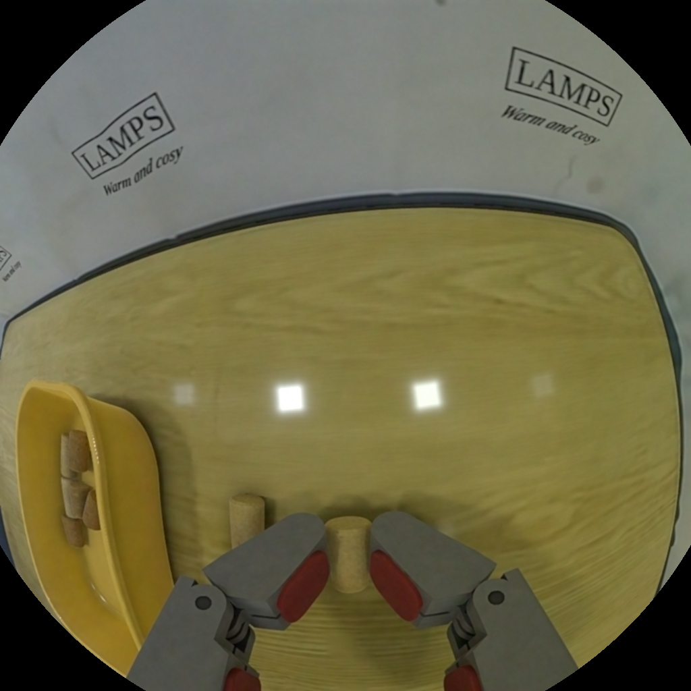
Between the point at (439, 430) and the point at (249, 320), the object deeper in the scene is the point at (249, 320).
Measured from the camera, the brown cork at (77, 462) is 14 centimeters away.
In this image, the depth of the point at (407, 519) is roughly 9 centimeters.
The point at (407, 519) lies at a distance from the brown cork at (77, 462) of about 26 centimeters.
Measured from the camera, the point at (214, 328) is 18 centimeters away.
